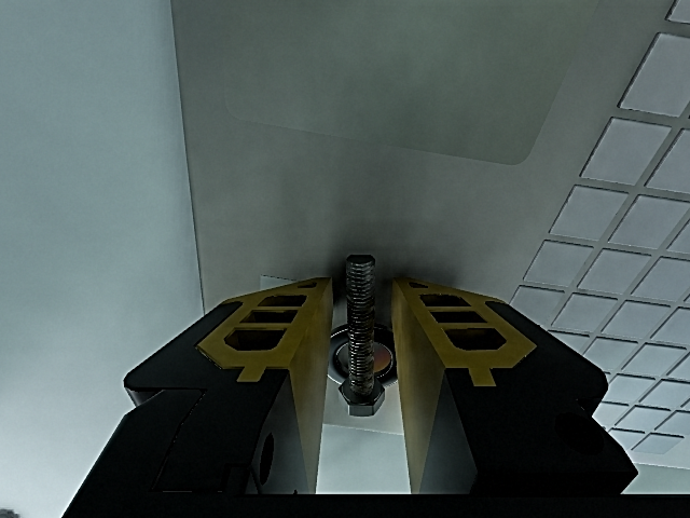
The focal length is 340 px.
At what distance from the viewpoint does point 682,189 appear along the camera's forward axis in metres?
0.09

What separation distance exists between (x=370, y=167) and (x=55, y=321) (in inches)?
5.98

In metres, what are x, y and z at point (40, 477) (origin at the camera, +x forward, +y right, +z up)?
(0.228, -0.195, -0.140)

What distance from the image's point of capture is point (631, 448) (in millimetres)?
157

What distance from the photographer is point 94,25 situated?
0.303ft

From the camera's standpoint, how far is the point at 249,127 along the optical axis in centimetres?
9.1

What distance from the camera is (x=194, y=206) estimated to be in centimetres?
10.6

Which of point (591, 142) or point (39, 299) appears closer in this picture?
point (591, 142)

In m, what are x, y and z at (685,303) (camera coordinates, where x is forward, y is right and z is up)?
(0.110, 0.113, -0.015)

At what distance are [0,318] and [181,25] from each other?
15.3cm

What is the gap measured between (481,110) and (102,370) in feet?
0.64

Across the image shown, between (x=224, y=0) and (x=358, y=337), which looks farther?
(x=358, y=337)

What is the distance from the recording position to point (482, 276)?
0.11 metres

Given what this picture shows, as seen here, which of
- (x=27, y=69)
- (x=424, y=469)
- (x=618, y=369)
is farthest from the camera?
(x=618, y=369)

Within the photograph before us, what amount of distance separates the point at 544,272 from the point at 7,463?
0.32 meters

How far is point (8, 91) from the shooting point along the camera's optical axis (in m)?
0.10

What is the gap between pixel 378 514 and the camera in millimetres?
34

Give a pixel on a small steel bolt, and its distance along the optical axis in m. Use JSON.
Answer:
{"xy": [352, 394], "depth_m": 0.128}
